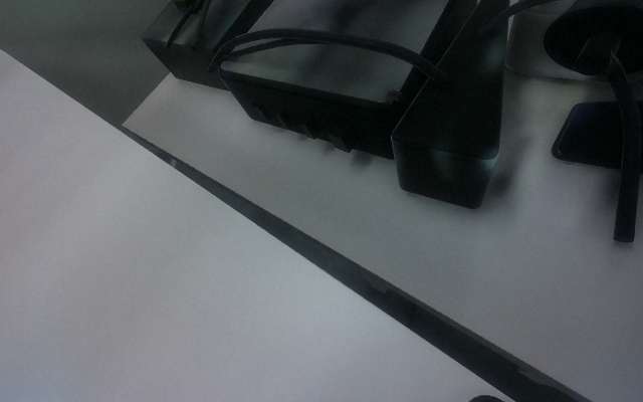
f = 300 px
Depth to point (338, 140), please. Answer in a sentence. That's 18.6 centimeters.
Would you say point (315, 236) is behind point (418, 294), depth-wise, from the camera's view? yes
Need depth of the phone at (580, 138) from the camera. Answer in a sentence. That's 16.4 centimeters.
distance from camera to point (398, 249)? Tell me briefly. Depth: 17.4 centimeters.
